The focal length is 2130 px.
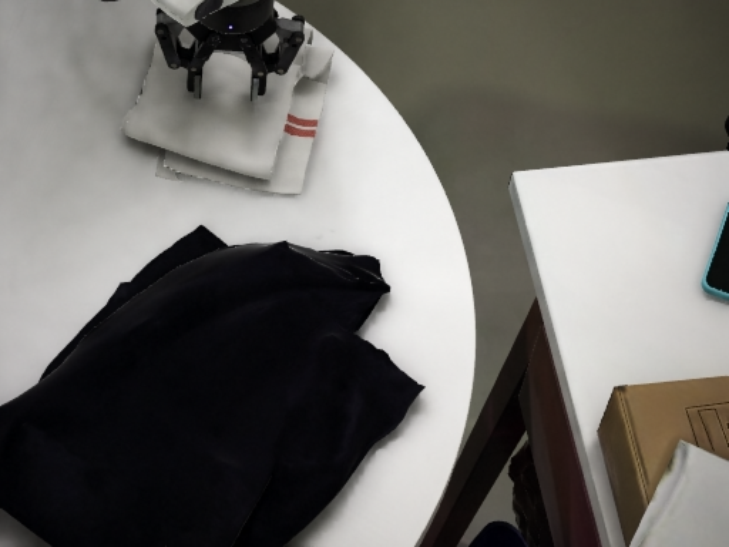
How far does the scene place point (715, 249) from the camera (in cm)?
197.9

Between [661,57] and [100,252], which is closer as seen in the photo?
[100,252]

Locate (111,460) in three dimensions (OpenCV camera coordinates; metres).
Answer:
(-0.206, 0.153, 1.742)

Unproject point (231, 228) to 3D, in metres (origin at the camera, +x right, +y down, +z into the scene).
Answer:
(-0.121, -0.041, 1.947)

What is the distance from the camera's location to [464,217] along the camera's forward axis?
2.90 m

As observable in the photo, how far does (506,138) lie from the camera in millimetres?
2985

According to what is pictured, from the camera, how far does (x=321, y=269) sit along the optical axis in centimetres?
188.2

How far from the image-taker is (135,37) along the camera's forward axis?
6.761 feet

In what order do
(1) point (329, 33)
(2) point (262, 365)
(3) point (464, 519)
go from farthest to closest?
(1) point (329, 33) → (3) point (464, 519) → (2) point (262, 365)

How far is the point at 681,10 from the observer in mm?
3152

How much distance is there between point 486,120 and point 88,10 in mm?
1025

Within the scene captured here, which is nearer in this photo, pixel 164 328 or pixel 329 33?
pixel 164 328

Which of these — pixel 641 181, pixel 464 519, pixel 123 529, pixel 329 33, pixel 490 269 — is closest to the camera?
pixel 123 529

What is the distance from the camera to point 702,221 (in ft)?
6.59

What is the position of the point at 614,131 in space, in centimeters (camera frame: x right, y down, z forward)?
(35.3, -20.0, 301.1)

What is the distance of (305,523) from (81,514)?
18.5 centimetres

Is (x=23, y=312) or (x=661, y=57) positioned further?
(x=661, y=57)

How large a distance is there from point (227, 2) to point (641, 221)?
455mm

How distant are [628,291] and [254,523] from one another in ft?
1.41

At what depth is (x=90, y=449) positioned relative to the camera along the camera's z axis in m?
1.74

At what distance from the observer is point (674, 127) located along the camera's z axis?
3.03 m

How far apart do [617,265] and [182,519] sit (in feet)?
1.64

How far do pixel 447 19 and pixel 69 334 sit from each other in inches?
53.35
